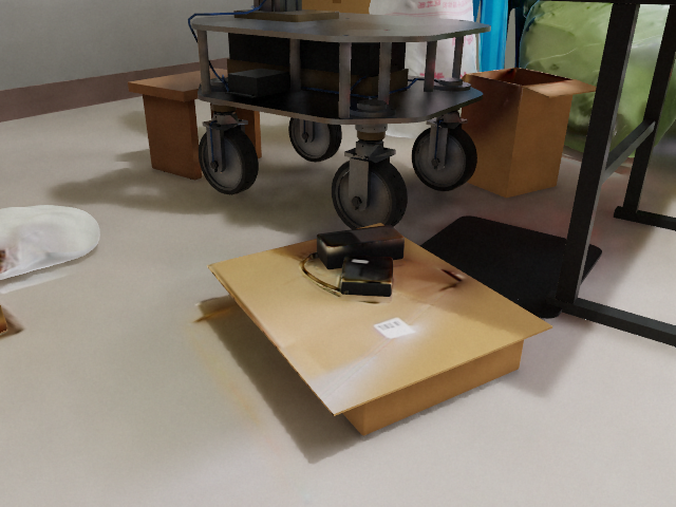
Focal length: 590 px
Q1. between the low wooden stool located at [174, 92] and the flat cardboard located at [357, 349] which is further from camera
A1. The low wooden stool is the farther one.

Q2. depth from camera for pixel [223, 25]
A2. Estimated at 3.8 ft.

Q3. For this image, determine the depth of pixel [528, 128].
A3. I'd say 4.7 ft.

Q4. Tell me if pixel [445, 91] is farther away than pixel [520, 2]. Return a boolean.
A4. false

Q5. Need depth of pixel [171, 165] from the camera.
A5. Somewhere near 5.3 ft.

Q6. What's the distance to pixel [171, 105] from the camera position?
A6. It's about 5.0 ft away.

